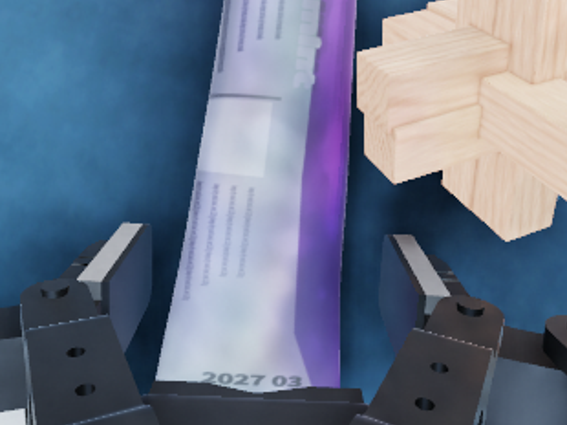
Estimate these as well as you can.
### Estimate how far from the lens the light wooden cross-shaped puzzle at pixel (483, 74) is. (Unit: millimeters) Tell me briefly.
Roughly 119 millimetres.

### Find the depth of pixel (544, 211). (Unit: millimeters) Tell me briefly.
Roughly 142 millimetres.

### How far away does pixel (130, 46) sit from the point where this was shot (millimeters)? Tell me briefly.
165 millimetres.

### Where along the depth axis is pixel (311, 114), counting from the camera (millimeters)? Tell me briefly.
I'd say 139 millimetres.

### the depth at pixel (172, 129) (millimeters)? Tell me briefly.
Estimated at 166 millimetres.

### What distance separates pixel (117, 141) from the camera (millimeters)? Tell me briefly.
Somewhere near 166 millimetres.

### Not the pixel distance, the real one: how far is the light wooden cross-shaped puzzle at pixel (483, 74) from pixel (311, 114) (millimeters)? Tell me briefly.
Close to 41 millimetres.

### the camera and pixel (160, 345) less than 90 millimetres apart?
nope

